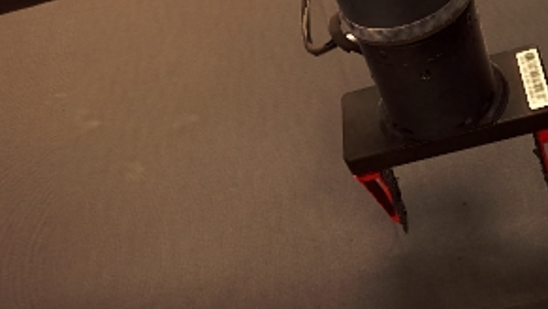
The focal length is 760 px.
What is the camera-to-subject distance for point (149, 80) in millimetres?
654

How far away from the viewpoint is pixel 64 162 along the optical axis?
591 millimetres

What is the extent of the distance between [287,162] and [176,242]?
97 mm

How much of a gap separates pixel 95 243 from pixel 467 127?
0.914 feet

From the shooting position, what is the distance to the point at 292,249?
0.489 meters

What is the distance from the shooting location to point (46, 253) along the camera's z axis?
0.525 meters

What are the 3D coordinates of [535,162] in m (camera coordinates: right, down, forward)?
(0.182, 0.006, 0.507)

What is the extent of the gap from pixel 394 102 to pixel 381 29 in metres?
0.050

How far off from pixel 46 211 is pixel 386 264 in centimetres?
24.4

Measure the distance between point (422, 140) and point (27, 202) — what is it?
0.318 metres

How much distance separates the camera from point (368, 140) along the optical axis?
15.02 inches

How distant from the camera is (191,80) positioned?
0.645 metres

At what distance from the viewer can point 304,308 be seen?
1.490ft

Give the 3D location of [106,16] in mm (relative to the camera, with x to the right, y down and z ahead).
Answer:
(-155, -131, 743)

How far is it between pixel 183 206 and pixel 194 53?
18.5 centimetres

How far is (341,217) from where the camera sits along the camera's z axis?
50.2 cm

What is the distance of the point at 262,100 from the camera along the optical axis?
60.8 cm

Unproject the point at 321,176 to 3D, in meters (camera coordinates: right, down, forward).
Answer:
(0.034, 0.015, 0.534)
